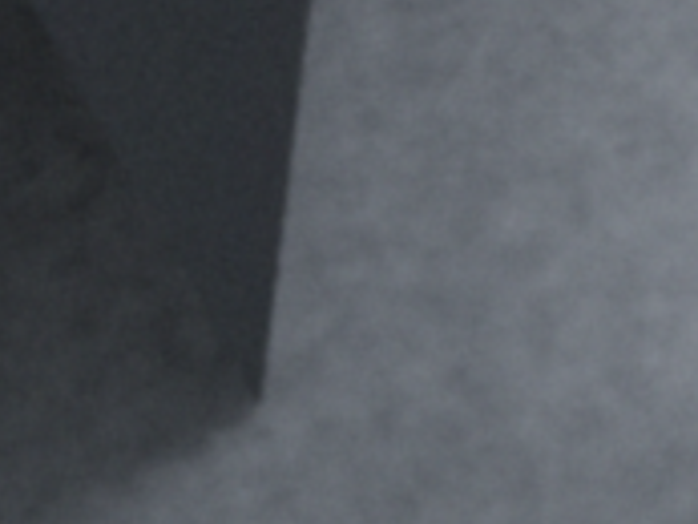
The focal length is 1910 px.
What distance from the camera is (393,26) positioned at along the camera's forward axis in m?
2.67

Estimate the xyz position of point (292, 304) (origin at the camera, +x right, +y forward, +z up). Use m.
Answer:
(-0.069, 2.445, -0.053)

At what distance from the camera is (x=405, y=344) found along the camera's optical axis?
7.770 ft

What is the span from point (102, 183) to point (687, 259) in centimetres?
81.0

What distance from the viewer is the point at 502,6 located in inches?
104.06

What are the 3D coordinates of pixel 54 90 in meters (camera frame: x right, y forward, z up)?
(-0.411, 2.757, 0.243)

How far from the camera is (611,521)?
216.4 cm

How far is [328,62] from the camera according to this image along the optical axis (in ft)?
8.73

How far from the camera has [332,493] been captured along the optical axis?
2.28 meters

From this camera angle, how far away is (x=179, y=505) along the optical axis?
2.32 metres

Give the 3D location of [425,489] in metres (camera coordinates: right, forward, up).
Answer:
(0.090, 2.249, -0.264)

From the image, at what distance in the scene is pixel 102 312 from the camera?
251.3 cm

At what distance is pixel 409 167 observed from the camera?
2.52m
